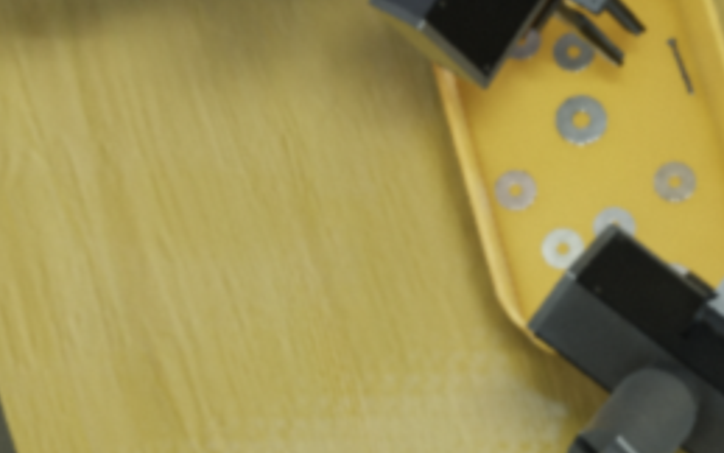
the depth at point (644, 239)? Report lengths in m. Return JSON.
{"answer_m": 2.16}

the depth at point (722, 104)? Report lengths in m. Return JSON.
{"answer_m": 2.14}

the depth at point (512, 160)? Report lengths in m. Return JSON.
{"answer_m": 2.18}

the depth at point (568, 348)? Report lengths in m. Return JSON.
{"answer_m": 1.96}

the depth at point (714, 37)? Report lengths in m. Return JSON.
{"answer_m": 2.13}

